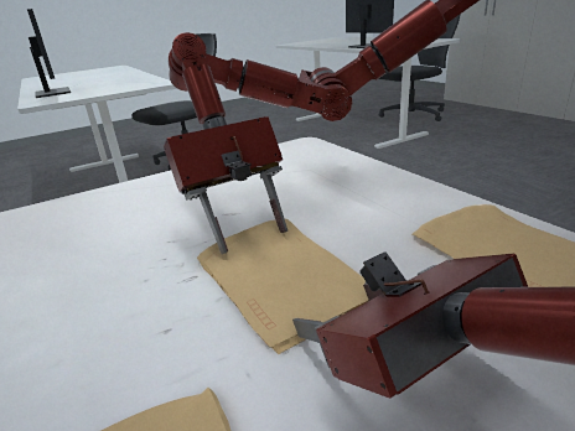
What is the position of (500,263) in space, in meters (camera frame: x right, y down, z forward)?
(0.172, 0.039, 0.328)

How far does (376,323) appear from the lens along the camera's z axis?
0.946 ft

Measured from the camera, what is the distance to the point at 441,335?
0.291 metres

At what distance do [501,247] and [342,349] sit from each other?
0.376 m

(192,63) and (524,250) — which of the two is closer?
(524,250)

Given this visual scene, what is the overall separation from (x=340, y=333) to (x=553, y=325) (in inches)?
5.24

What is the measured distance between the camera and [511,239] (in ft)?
1.910

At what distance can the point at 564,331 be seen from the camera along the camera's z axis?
0.214 metres

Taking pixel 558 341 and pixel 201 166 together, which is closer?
pixel 558 341

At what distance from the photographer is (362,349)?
27.6 cm

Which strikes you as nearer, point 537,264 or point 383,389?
point 383,389

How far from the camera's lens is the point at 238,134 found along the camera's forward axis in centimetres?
60.9

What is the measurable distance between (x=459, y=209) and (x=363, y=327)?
44.0cm

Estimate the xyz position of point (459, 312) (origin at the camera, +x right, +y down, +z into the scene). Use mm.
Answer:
(119, 68, 282)

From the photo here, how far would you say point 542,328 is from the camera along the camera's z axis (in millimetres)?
225

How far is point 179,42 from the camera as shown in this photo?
24.05 inches

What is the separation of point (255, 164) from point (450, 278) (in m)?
0.356

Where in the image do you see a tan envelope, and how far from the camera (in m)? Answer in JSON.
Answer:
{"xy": [208, 253], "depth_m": 0.603}
